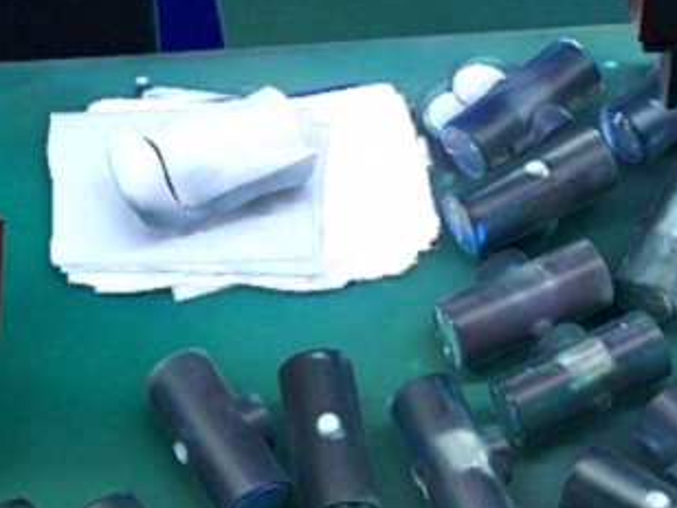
If I drew a straight line from the surface at (135, 73) to the surface at (18, 251), how long would it be? Report lengths in meters. Just the number.

0.16

Along the viewing direction, how far away is the surface at (533, 423)? Report lengths in meters. Just the number.

1.54

How far back from the lens is the surface at (392, 223)? Report lengths in meters. Just the number.

1.66

Checking: how far is the surface at (392, 223) from the surface at (170, 304)? Report lengths in meters. Just the number.

0.16

the depth at the surface at (135, 73)? Report lengths in meters. Just the number.

1.74

Depth to the surface at (18, 251), please. Report lengths in meters. Just the number.

1.66

How far does the surface at (429, 45) lie from the point of view of this shot? Report lengths in meters. Just the number.

1.75

The surface at (170, 304) — depth? Report lengths in meters. Just the number.

1.63

